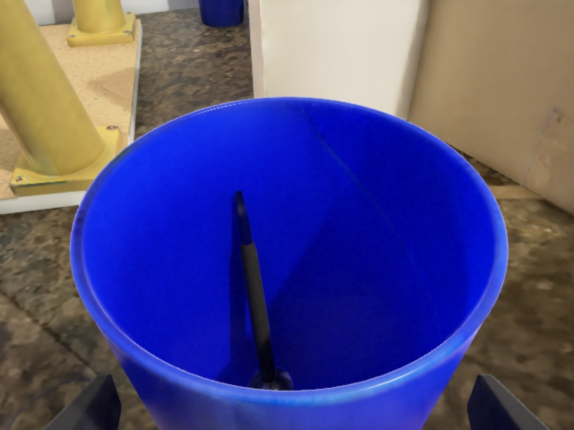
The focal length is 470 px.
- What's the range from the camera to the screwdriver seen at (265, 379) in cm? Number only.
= 14
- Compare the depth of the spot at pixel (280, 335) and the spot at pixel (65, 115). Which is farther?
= spot at pixel (65, 115)
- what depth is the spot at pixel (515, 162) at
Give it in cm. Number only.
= 32
